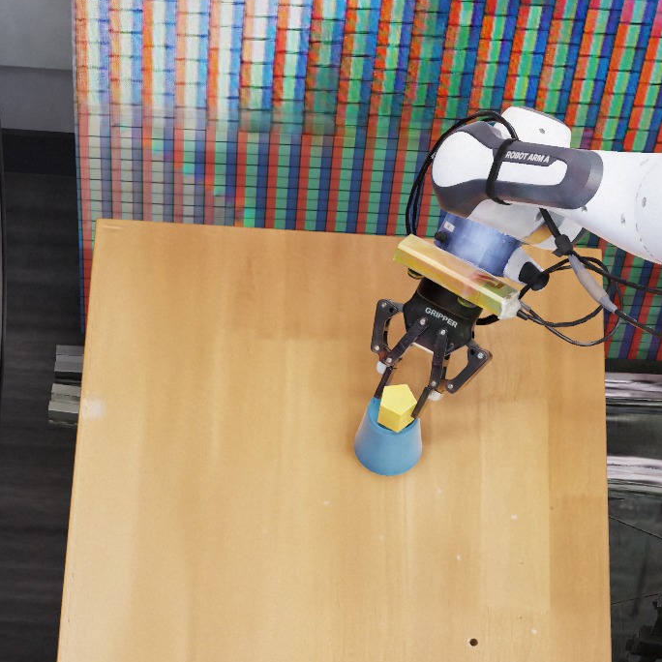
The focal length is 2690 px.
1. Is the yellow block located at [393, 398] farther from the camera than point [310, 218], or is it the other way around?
Point [310, 218]
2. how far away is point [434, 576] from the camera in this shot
2.97 m
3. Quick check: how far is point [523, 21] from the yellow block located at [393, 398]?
0.53 m
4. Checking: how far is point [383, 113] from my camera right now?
3.34 m
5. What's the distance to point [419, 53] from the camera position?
3.24 m
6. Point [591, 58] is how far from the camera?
3.24 m
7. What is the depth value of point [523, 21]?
3.19 m
